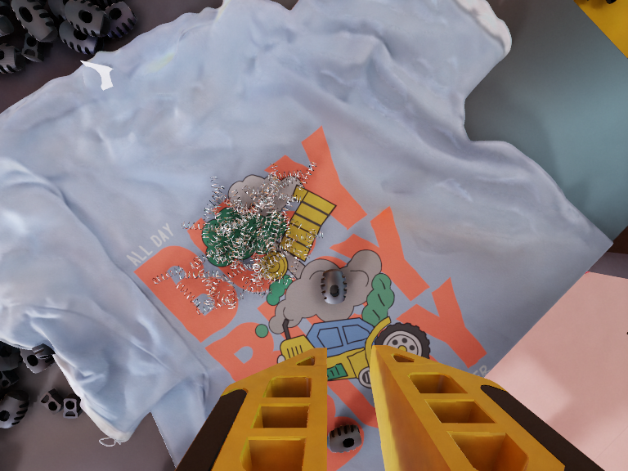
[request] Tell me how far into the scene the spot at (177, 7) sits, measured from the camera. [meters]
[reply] 0.190 metres
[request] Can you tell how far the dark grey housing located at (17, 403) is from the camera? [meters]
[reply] 0.193 metres
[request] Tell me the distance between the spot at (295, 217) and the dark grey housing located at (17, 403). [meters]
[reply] 0.209 metres
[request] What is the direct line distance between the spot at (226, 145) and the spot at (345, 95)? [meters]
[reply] 0.079 metres
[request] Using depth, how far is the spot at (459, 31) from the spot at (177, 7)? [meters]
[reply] 0.174 metres
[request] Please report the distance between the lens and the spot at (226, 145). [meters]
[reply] 0.195 metres
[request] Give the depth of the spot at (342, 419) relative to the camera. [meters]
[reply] 0.206 metres
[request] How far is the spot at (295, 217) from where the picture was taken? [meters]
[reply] 0.198 metres
